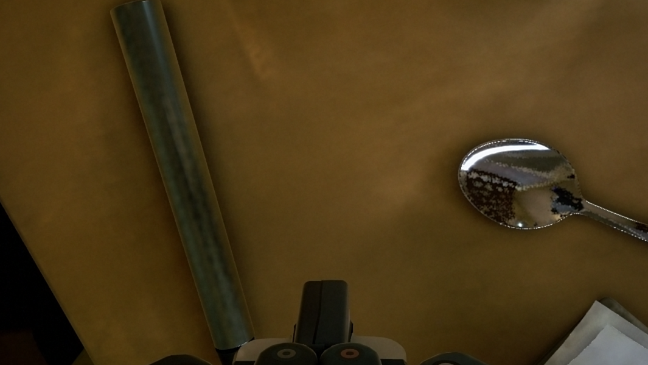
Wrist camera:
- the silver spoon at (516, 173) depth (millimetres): 307
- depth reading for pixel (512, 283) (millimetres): 325
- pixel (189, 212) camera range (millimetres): 293
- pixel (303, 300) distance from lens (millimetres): 159
